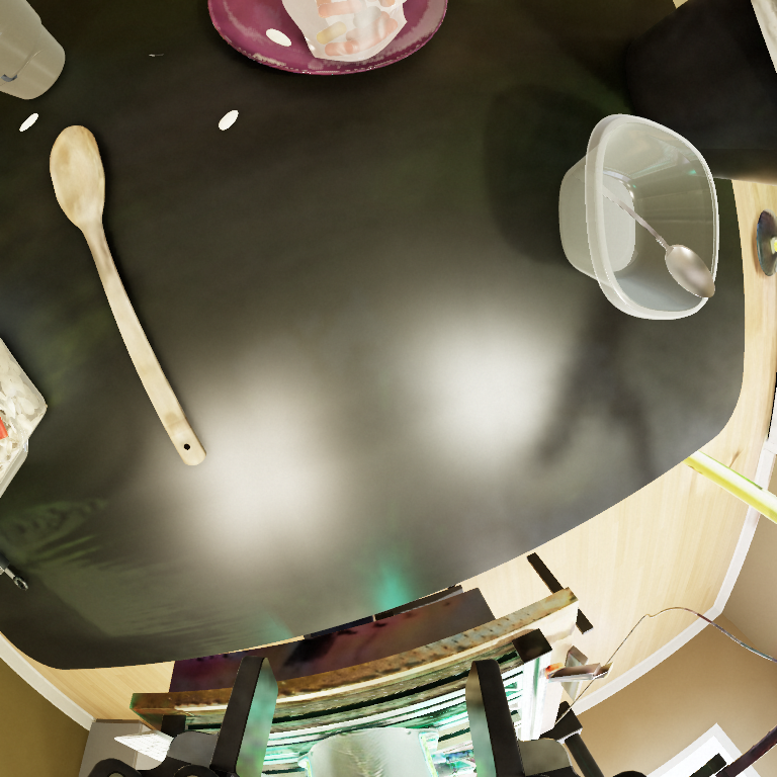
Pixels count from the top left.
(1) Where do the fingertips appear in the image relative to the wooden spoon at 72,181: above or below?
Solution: The fingertips appear below the wooden spoon at 72,181 in the image.
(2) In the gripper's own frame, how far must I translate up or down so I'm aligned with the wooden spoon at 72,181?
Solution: Shift 19.8 cm up.
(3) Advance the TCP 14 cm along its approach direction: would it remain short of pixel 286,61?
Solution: Yes.
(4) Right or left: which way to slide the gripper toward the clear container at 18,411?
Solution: Left, that's it.
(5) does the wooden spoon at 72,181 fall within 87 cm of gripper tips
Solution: Yes.
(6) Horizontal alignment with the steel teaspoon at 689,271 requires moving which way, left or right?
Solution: I'd say right.
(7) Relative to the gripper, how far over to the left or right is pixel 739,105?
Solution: From here, 28.2 cm right.
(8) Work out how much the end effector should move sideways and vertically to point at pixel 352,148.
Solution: It needs 2.2 cm left and 20.0 cm up.
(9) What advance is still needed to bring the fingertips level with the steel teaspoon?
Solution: 22.5 cm or so.
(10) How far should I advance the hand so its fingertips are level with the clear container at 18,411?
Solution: 13.2 cm ahead.
